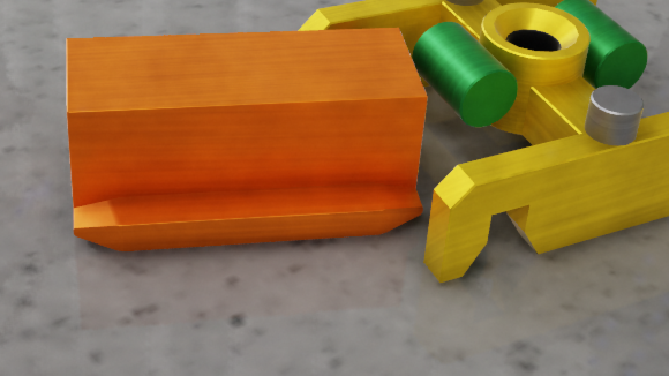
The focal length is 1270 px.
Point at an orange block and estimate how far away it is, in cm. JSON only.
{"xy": [260, 141], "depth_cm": 21.4}
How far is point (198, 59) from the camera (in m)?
0.219
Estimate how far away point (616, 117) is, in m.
0.211
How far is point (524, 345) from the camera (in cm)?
20.3
